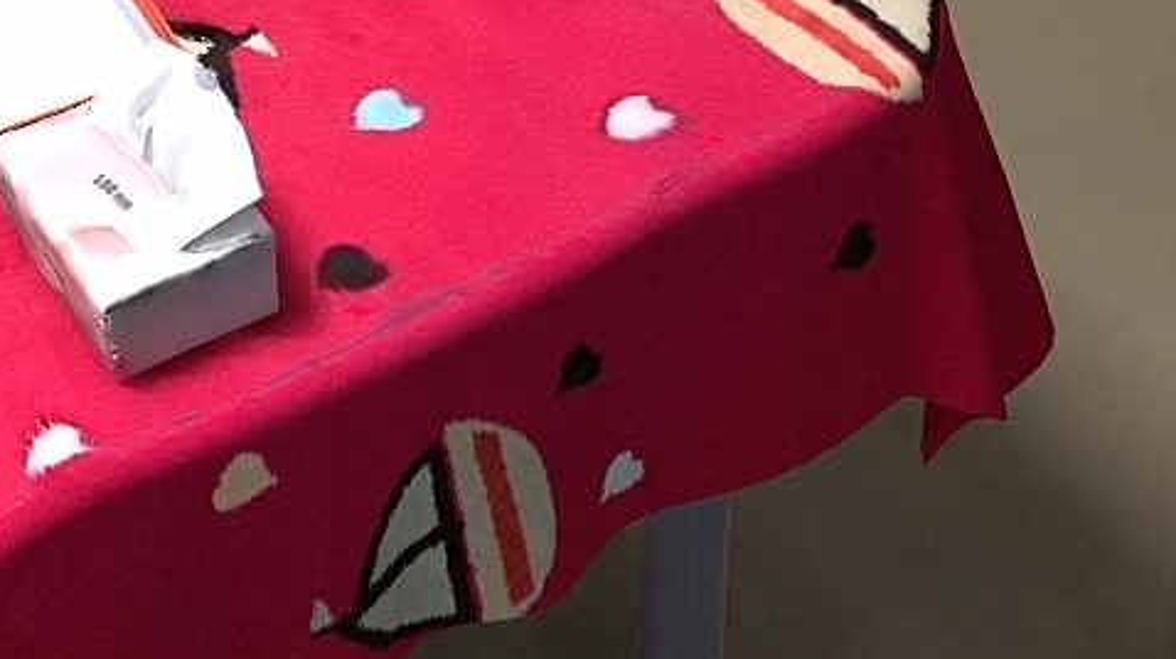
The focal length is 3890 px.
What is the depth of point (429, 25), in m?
1.889
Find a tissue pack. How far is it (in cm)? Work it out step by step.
Position in the image: (121, 158)
Endpoints: (88, 101), (219, 336)
Size in pixels = √((219 − 88)² + (336 − 101)²) = 269 px
Physical size ≈ 12.4 cm
Distance = focal length × physical size ÷ size in pixels = 3890 × 12.4 ÷ 269 = 179.3 cm
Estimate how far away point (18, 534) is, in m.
1.667
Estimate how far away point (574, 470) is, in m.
1.850
